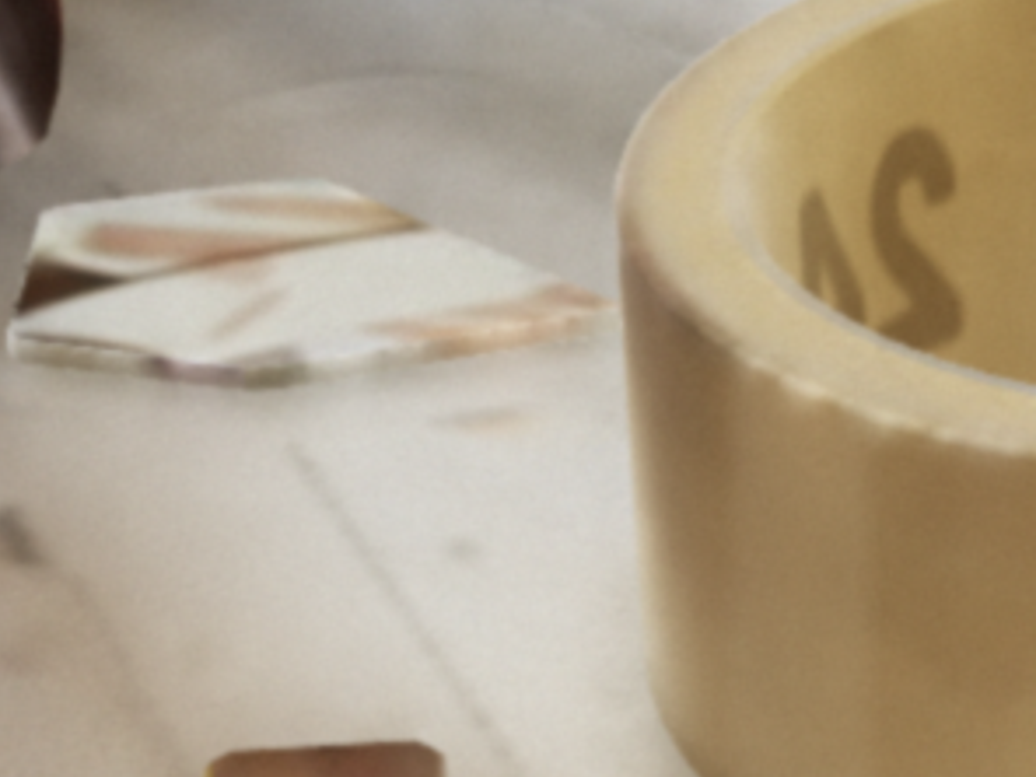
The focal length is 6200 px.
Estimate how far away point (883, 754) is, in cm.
41.9
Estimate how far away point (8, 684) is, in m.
0.460
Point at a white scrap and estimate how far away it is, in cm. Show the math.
Pixel: (278, 292)
Edge pixels: (11, 317), (510, 256)
Size in the image = √((510 − 11)² + (317 − 256)²) = 503 px
Physical size ≈ 4.2 cm
Distance = focal length × physical size ÷ size in the image = 6200 × 4.2 ÷ 503 = 51.8 cm
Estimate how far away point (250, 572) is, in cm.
47.4
